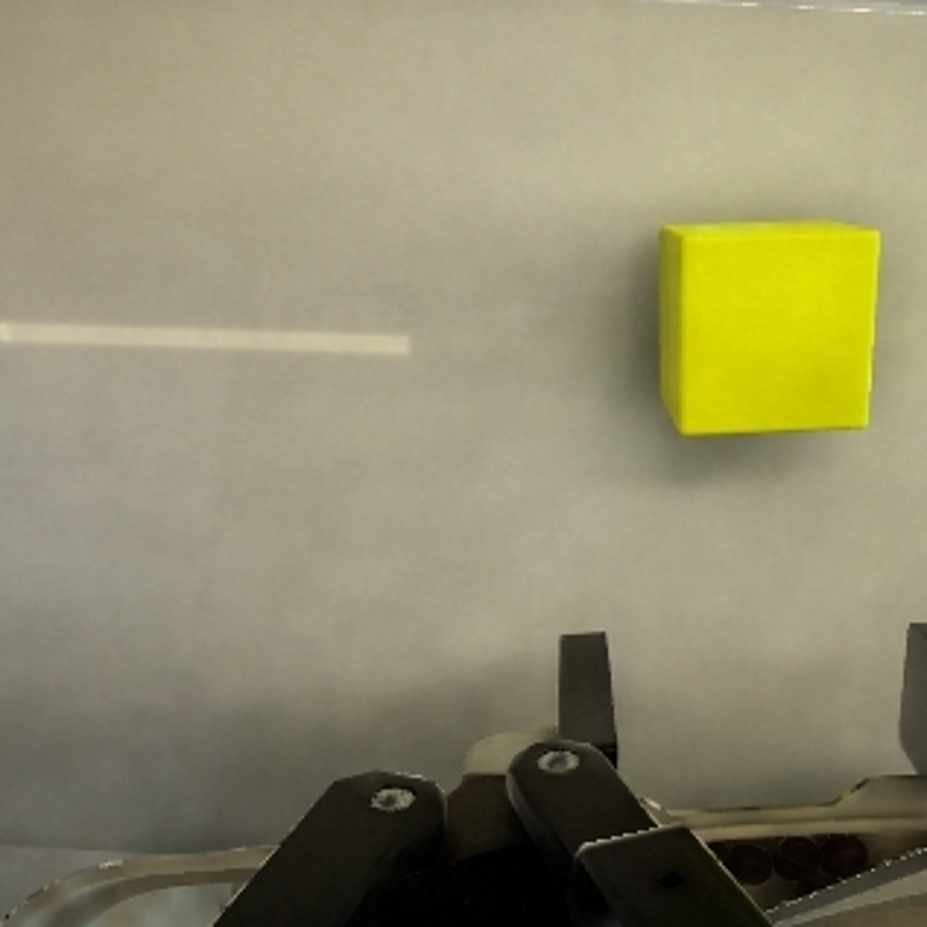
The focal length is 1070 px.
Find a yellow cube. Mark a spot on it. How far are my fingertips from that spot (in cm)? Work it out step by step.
Where the fingertips would meet: at (750, 677), depth ≈ 17.1 cm
Yellow cube: at (735, 328), depth ≈ 15.0 cm
Forward = object depth - fingertip depth = 15.0 - 17.1 = -2.1 cm
Right of the fingertips ≈ -0.5 cm
Down from the fingertips ≈ -5.1 cm
Distance = √(forward² + right² + down²) = √((-2.1)² + (-0.5)² + (-5.1)²) = 5.5 cm
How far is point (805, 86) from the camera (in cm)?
16.5
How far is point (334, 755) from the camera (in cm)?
20.2
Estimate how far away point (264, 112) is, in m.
0.162
